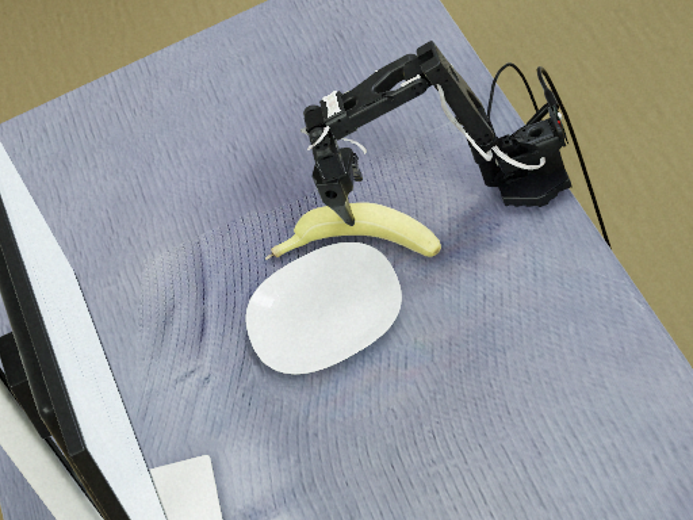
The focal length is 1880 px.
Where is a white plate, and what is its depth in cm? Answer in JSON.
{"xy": [298, 336], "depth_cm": 235.3}
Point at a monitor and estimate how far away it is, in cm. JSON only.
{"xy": [98, 478], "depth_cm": 162.5}
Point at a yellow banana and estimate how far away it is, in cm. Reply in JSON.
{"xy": [311, 230], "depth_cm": 244.7}
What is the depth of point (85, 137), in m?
2.802
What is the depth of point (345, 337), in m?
2.323
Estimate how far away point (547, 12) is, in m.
3.785
